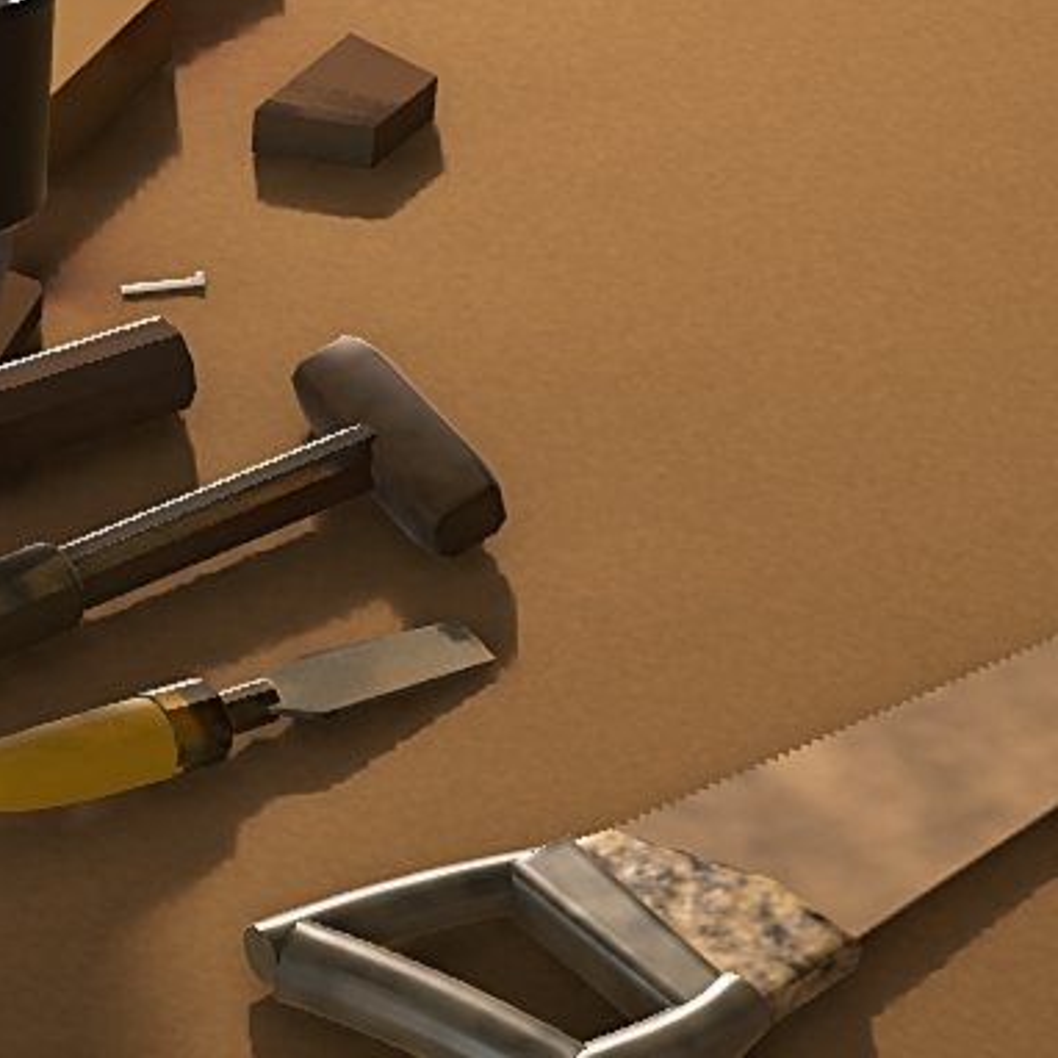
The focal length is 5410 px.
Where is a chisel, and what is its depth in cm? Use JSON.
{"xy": [300, 685], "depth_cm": 182.7}
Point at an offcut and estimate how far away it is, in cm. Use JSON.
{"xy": [358, 106], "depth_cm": 208.9}
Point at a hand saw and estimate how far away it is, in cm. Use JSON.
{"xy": [707, 907], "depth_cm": 173.7}
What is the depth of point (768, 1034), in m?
1.721
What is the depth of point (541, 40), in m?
2.168
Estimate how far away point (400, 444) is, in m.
1.906
